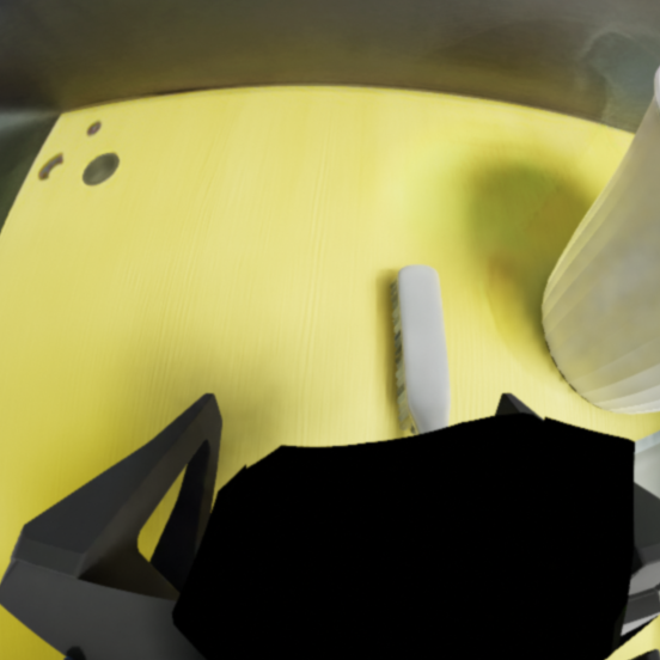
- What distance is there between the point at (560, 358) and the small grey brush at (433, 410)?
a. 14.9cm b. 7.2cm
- a
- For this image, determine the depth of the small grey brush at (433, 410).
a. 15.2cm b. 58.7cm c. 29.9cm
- c
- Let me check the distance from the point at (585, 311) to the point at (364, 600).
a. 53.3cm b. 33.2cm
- b
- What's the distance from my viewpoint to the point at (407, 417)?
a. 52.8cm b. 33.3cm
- b
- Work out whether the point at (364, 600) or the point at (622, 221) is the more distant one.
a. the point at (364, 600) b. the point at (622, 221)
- b
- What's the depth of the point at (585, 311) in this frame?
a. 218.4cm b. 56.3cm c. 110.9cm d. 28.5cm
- d
